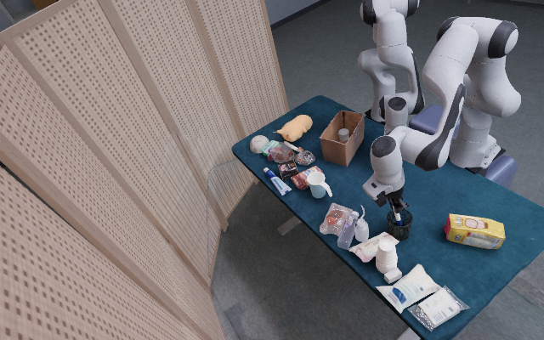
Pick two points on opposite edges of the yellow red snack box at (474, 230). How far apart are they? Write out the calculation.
Real size: about 11.0 cm
Edges: (471, 245), (477, 216)
Apparent size = sqrt((477 - 471)^2 + (245 - 216)^2) = 30 px
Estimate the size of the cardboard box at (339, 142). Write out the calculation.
Real size: about 28.2 cm
Edges: (328, 161), (356, 113)
Apparent size = sqrt((356 - 328)^2 + (161 - 113)^2) = 56 px
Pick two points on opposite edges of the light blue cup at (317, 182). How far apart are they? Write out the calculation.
Real size: about 11.7 cm
Edges: (314, 172), (322, 196)
Apparent size = sqrt((322 - 314)^2 + (196 - 172)^2) = 25 px
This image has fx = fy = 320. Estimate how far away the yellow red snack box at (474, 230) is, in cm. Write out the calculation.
Distance from the camera = focal length * real size / apparent size = 320 * 11.0 / 30 = 117.3 cm
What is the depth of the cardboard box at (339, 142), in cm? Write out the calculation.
Distance from the camera = focal length * real size / apparent size = 320 * 28.2 / 56 = 161.1 cm
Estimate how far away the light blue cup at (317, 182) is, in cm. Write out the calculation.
Distance from the camera = focal length * real size / apparent size = 320 * 11.7 / 25 = 149.8 cm
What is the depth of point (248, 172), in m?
2.570
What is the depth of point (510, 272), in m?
1.079
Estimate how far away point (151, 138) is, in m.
1.595
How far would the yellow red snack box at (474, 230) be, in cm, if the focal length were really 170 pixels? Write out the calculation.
Distance from the camera = focal length * real size / apparent size = 170 * 11.0 / 30 = 62.3 cm
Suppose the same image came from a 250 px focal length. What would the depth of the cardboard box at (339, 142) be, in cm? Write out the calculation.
Distance from the camera = focal length * real size / apparent size = 250 * 28.2 / 56 = 125.9 cm
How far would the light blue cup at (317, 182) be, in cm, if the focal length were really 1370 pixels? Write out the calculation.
Distance from the camera = focal length * real size / apparent size = 1370 * 11.7 / 25 = 641.2 cm
